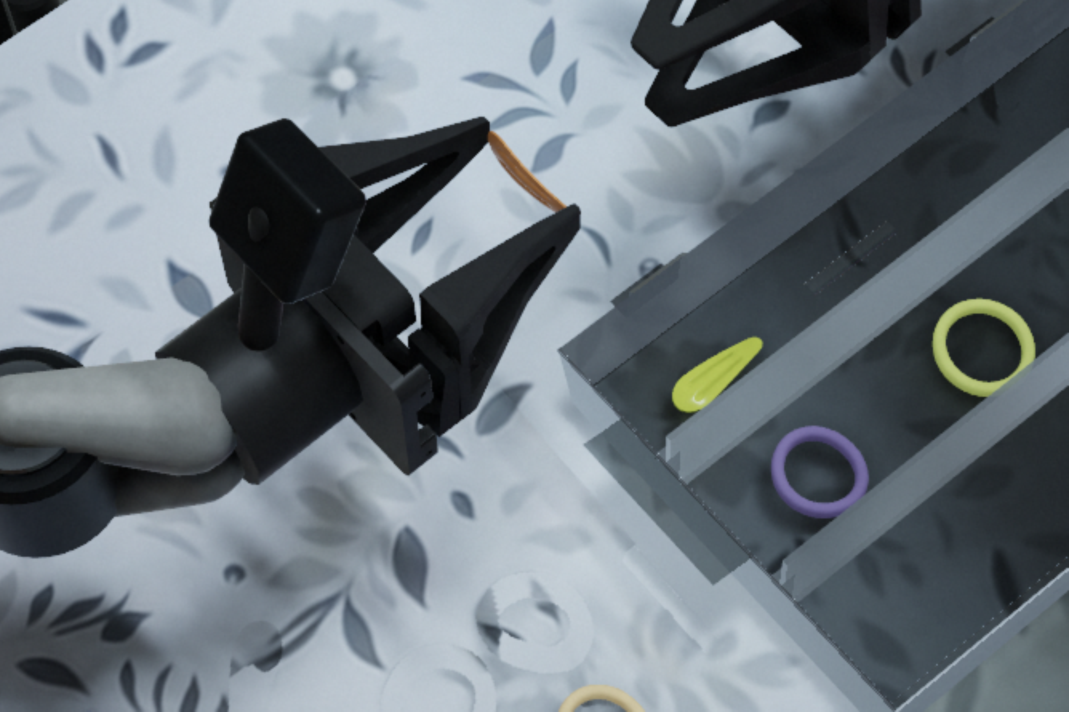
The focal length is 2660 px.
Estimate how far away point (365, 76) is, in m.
1.170
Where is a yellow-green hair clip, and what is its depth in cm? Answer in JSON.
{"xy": [698, 383], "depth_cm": 108.5}
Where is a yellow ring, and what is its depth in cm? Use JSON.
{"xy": [975, 384], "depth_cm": 107.6}
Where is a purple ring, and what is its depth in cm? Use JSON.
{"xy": [858, 458], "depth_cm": 106.3}
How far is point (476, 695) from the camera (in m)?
1.038
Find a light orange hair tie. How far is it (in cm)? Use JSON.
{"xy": [616, 693], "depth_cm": 102.8}
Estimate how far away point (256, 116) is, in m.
1.163
